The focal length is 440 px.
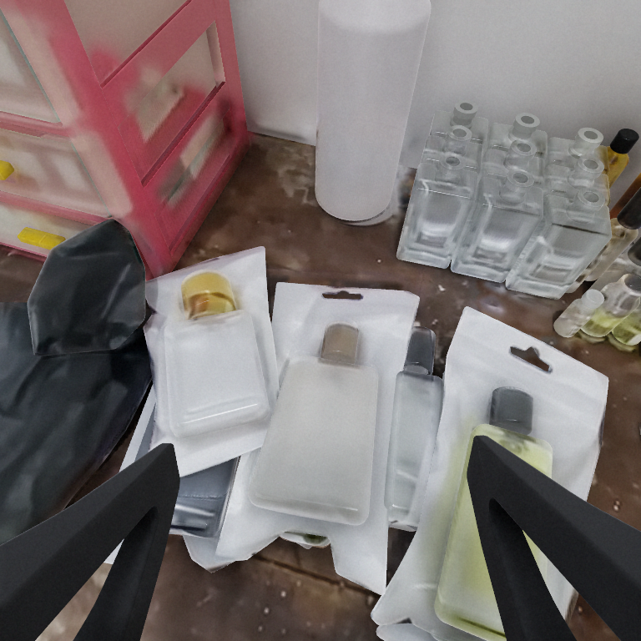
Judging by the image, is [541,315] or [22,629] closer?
[22,629]

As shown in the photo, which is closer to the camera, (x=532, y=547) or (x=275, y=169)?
(x=532, y=547)

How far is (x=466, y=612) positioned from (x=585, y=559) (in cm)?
11.7

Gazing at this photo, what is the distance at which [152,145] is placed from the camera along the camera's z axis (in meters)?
0.25

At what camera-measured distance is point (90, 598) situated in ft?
0.64

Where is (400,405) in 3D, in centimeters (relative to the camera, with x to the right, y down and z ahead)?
(3.8, 4.0, 20.8)

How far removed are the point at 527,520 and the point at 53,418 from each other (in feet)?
0.62

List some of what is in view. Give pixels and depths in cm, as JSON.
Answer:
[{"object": "white plastic bottle", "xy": [365, 90], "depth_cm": 23.3}, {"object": "square glass bottle", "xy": [548, 257], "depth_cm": 25.4}, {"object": "bagged frosted bottle", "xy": [312, 492], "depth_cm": 18.0}, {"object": "bagged clear bottle", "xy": [214, 391], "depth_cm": 19.8}]

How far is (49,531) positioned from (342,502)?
12.7 centimetres

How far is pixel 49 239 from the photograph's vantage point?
0.844 feet

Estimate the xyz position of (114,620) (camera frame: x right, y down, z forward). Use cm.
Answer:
(-4.1, 6.0, 8.7)

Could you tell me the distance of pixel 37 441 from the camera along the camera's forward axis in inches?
7.26

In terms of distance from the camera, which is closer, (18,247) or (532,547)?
(532,547)

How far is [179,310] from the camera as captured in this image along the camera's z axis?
0.24 metres

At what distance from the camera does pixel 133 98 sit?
0.690 ft

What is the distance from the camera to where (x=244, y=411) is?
194mm

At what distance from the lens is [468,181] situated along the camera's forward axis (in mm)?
252

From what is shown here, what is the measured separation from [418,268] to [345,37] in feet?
0.47
